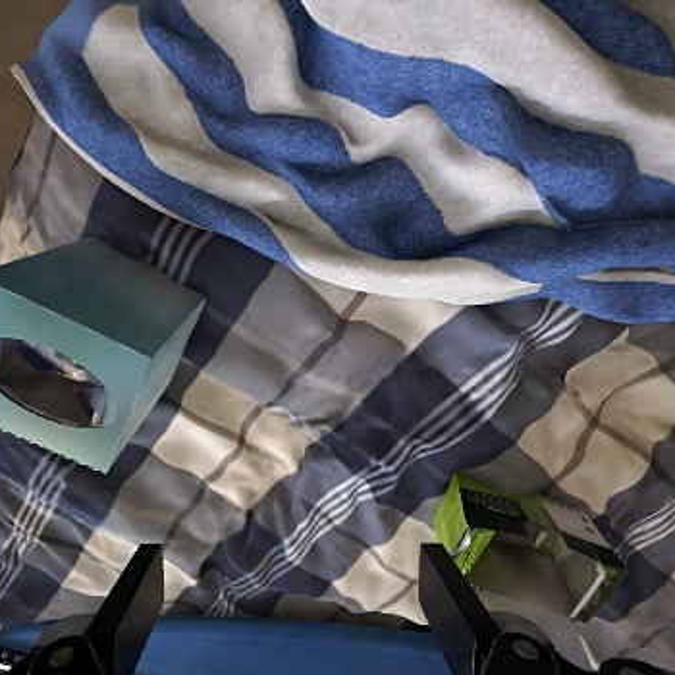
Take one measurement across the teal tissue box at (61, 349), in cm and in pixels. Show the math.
Physical span ≈ 16.5 cm
Endpoints: (24, 439), (107, 243)
Span in pixels = √((107 − 24)² + (439 − 243)²) = 213 px
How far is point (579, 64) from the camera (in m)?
0.189
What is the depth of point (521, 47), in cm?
19.1
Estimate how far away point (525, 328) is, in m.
0.334
